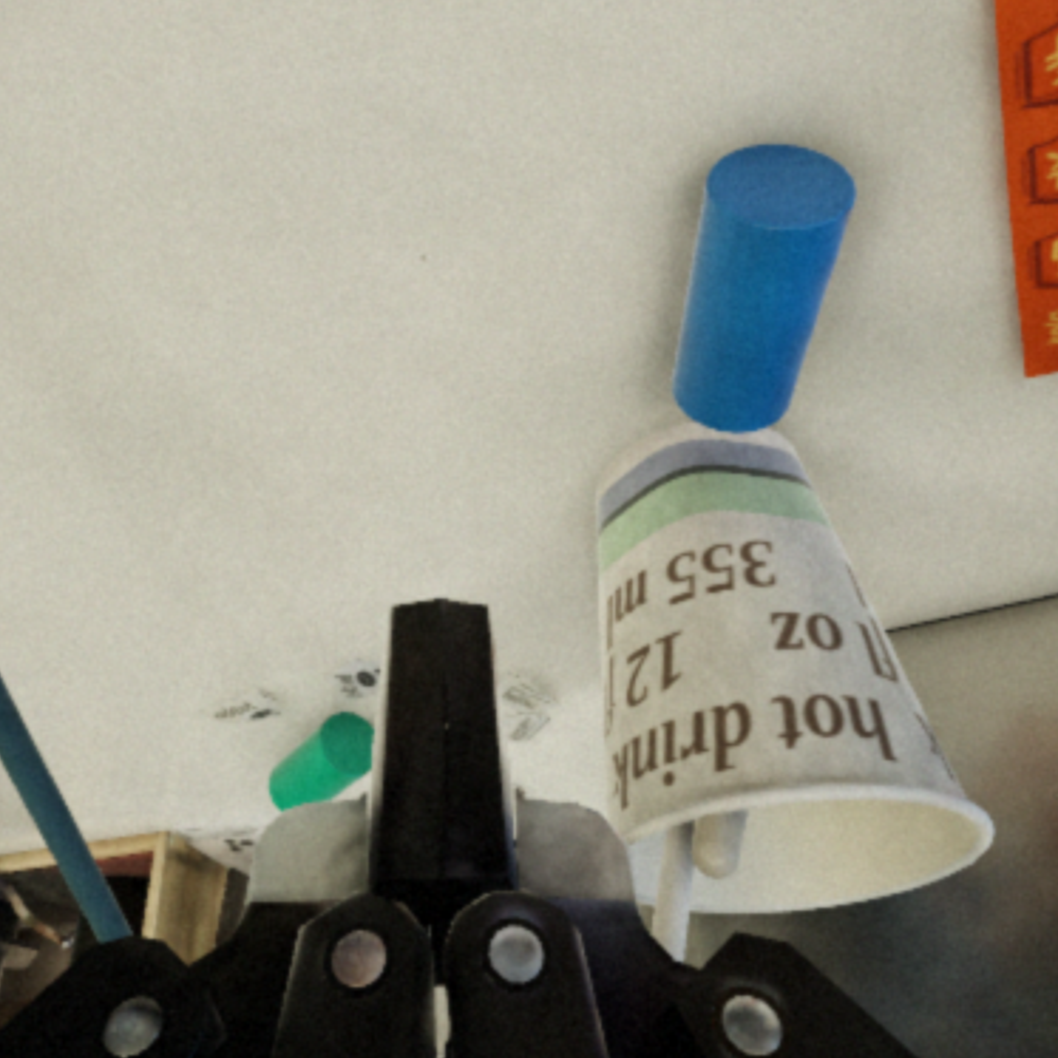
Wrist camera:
Would you mind estimating how wide the blue block at pixel (770, 324) is?
=> 2.8cm
Guess how far the blue block at pixel (770, 324) is from the lens.
=> 20.3cm
what length is the blue block at pixel (770, 324)
=> 6.6cm
